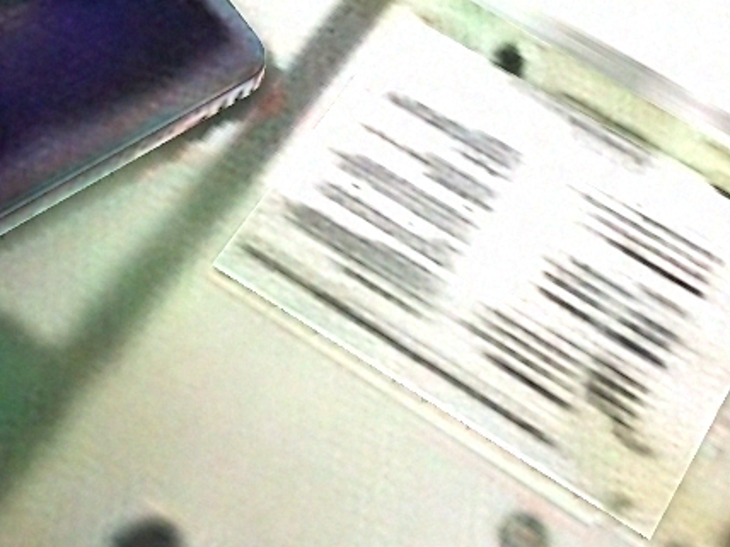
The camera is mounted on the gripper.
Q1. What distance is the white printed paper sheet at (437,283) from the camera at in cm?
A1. 29.7

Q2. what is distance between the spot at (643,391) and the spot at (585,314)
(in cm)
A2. 2.2

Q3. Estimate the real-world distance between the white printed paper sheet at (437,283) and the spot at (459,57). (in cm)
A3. 6.2

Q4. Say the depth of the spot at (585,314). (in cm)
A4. 29.6

